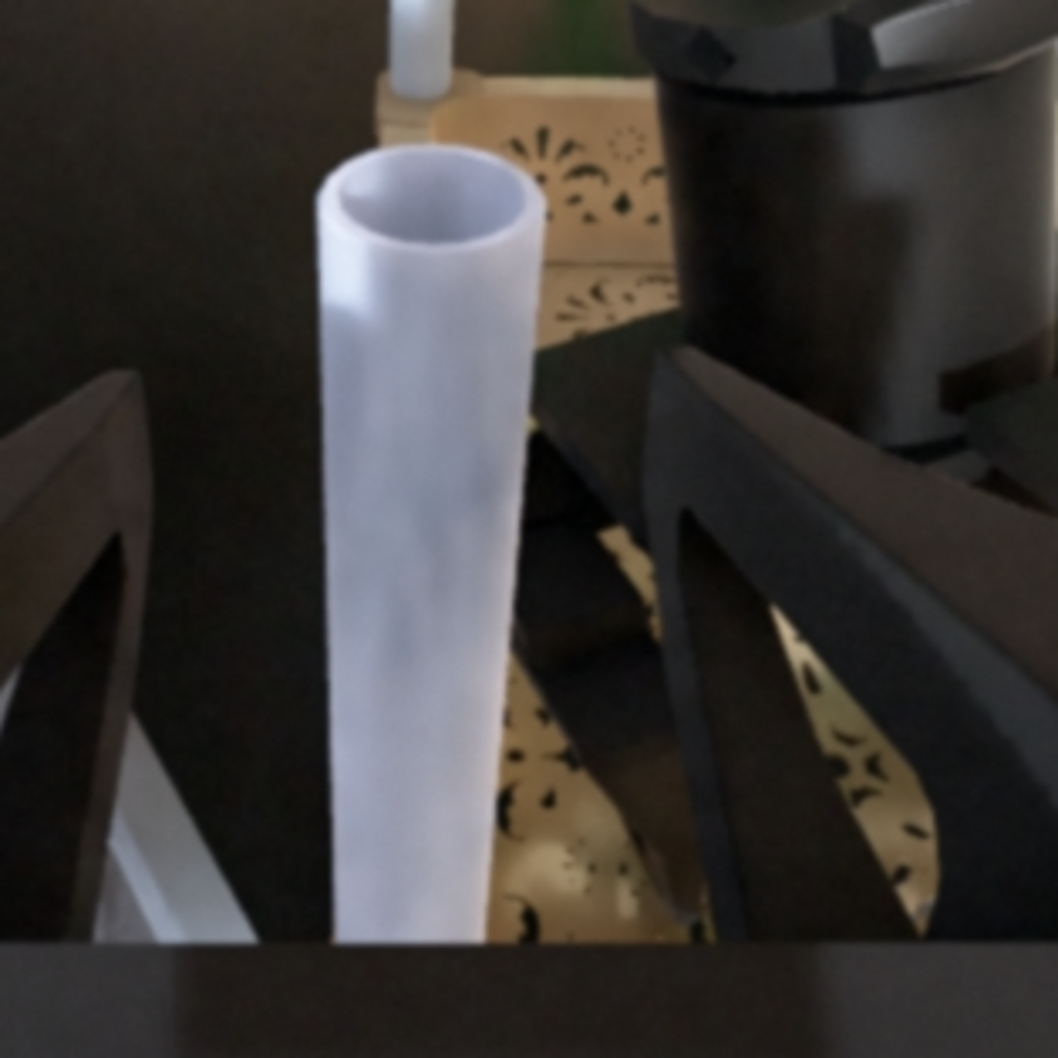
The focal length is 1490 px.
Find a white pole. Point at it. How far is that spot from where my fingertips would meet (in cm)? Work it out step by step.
Where the fingertips would meet: pixel (397, 424), depth ≈ 12.9 cm
White pole: pixel (446, 527), depth ≈ 13.1 cm
Ahead = object depth - fingertip depth = 13.1 - 12.9 = 0.2 cm
Right of the fingertips ≈ 0.4 cm
Down from the fingertips ≈ 0.9 cm
Straight-line distance = √(ahead² + right² + down²) = √(0.2² + 0.4² + 0.9²) = 1.0 cm
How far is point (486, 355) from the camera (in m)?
0.12
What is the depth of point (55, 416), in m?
0.11
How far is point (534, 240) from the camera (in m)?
0.12
